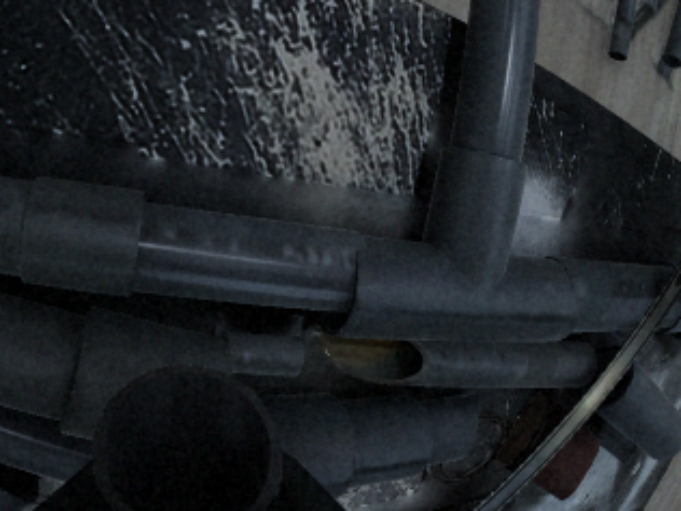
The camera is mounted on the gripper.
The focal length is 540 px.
Question: Tell me how far into the scene the large pipe assembly at column 466, row 238 sits, measured from the camera. Use a full sentence.
Answer: The estimated depth of the large pipe assembly at column 466, row 238 from the camera is 181 millimeters.

Question: Calculate the distance from the spot at column 179, row 287 to the large pipe assembly at column 466, row 238. Use a full sentence.
Answer: The distance of the spot at column 179, row 287 from the large pipe assembly at column 466, row 238 is about 96 millimeters.

Question: Estimate how far the spot at column 195, row 456 lies from the spot at column 104, row 223 in the physical scene. Use a full sentence.
Answer: The estimated distance from the spot at column 195, row 456 to the spot at column 104, row 223 is 76 millimeters.

Question: Tell me the distance from the camera to the spot at column 438, row 223. Use a full sentence.
Answer: From the lens, the spot at column 438, row 223 is about 186 millimeters away.

Question: Report the depth value at the spot at column 104, row 223. Use a full sentence.
Answer: Seen from the camera, the spot at column 104, row 223 lies at a depth of 133 millimeters.

